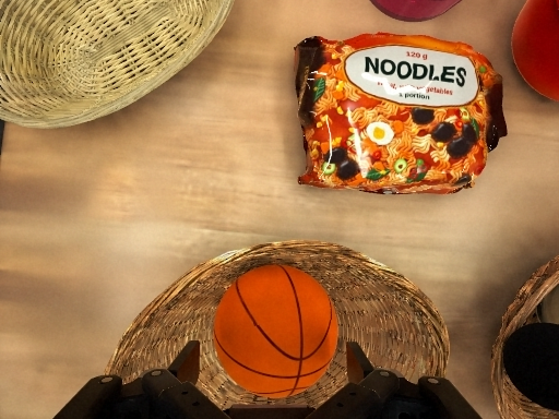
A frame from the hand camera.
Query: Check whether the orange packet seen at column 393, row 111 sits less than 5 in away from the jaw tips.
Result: no
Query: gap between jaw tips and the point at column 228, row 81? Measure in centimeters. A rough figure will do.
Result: 23
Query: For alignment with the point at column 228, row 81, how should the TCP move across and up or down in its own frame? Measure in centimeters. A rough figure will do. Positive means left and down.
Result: (+4, -21)
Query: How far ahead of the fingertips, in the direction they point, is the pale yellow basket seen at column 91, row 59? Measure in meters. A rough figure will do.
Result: 0.08
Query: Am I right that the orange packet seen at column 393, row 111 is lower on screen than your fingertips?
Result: no
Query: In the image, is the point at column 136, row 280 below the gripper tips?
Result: no
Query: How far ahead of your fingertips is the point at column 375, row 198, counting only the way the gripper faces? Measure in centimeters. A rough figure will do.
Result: 8
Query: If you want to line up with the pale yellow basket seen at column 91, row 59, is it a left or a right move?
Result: left
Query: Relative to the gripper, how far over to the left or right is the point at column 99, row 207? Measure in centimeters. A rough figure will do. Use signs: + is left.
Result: +16
